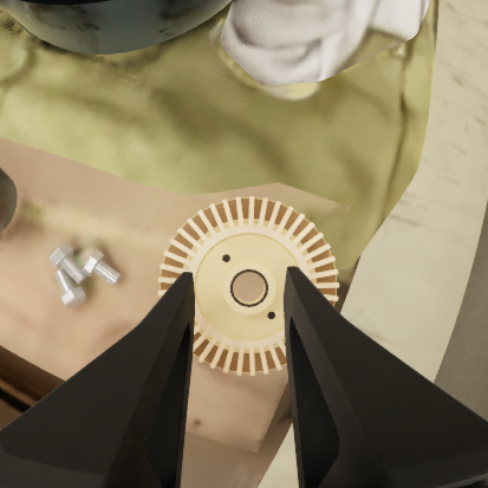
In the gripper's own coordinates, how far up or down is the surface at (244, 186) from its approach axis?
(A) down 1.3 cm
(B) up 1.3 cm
B
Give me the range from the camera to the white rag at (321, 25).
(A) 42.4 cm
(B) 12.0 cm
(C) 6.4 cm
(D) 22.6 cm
B
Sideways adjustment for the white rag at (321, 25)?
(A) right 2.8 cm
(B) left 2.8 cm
A
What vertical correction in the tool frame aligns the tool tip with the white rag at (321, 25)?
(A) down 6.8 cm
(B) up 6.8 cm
B
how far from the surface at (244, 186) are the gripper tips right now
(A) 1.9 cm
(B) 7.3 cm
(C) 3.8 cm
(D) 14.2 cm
C
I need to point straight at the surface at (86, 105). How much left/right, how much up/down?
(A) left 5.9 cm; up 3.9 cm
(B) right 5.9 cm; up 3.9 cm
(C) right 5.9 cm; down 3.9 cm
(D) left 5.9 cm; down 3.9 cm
A
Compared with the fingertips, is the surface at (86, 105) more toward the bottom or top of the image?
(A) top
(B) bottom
A
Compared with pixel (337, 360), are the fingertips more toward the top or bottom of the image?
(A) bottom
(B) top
B
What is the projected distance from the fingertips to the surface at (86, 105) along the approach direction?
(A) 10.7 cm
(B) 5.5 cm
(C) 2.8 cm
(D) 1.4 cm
B
